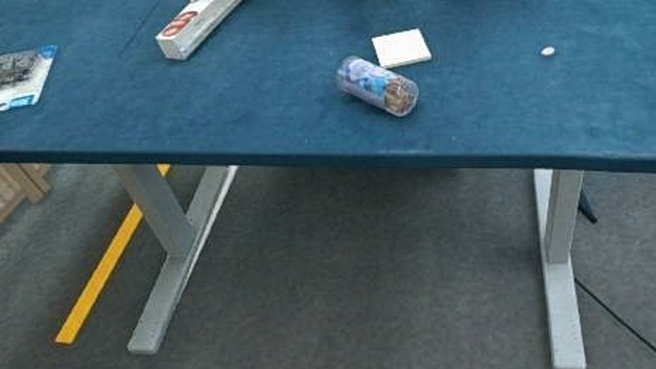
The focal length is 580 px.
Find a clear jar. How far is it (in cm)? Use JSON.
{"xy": [402, 92], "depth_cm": 76.9}
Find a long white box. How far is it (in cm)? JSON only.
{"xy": [173, 34], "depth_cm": 94.0}
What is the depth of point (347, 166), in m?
0.78
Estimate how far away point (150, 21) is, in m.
1.07
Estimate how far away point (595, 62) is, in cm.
84.3
